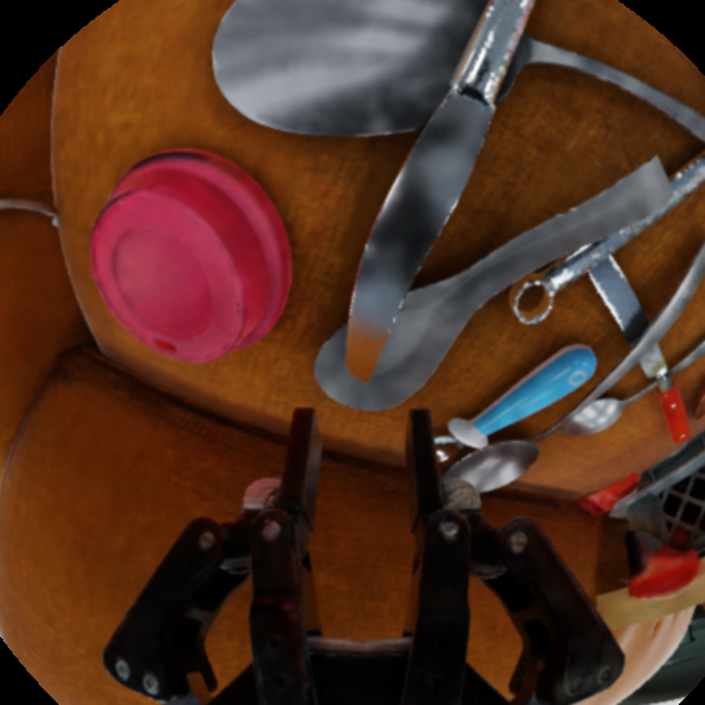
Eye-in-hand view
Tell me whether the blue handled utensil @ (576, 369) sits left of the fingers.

nope

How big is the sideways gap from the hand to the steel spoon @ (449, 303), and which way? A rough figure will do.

3 cm to the right

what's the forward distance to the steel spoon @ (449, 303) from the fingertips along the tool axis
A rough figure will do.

~3 cm

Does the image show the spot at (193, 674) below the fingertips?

yep

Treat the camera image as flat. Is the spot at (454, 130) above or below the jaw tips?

above

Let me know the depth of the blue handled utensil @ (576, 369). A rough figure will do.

~12 cm

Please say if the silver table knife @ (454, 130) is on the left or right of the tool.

right

